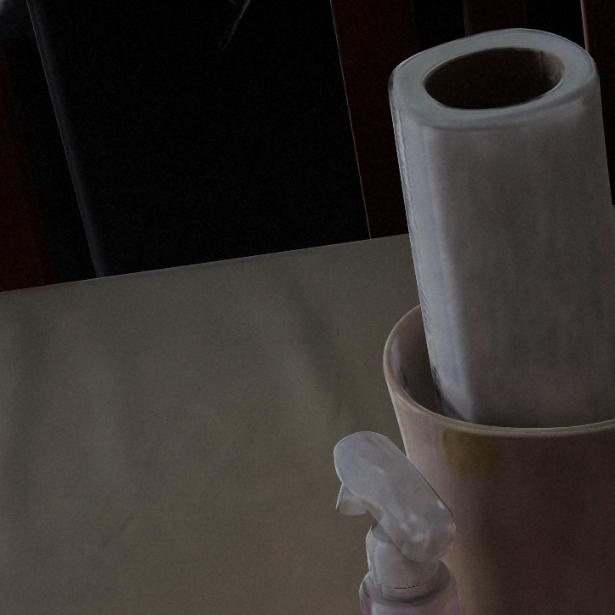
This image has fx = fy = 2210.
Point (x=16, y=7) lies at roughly 189 cm from the camera.
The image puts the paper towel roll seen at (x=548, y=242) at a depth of 74 cm.
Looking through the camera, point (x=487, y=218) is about 73 cm away.
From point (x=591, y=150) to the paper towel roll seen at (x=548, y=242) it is 3 cm.
